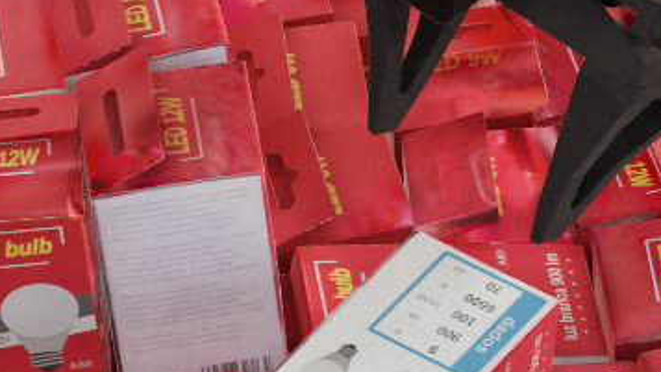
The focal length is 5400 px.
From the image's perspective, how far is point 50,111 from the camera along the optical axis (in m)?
1.831

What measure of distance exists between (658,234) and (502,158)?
0.071 m

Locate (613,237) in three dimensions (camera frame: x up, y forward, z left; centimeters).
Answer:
(-1.8, 192.2, -10.1)

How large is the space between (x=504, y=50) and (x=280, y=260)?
129 millimetres

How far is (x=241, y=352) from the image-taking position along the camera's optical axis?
1.866 metres

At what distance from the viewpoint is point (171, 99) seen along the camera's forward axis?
1.836 m

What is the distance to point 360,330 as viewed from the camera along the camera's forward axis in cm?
181.1

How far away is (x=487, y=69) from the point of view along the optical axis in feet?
6.520

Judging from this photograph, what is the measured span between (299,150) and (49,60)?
0.128 metres

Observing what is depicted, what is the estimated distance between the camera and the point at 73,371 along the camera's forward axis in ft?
6.092

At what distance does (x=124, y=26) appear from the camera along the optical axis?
1.856m

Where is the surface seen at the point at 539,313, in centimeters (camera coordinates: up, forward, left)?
(-4.3, 181.9, -7.0)

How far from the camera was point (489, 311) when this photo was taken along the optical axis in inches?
71.62

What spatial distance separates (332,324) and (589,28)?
178 mm
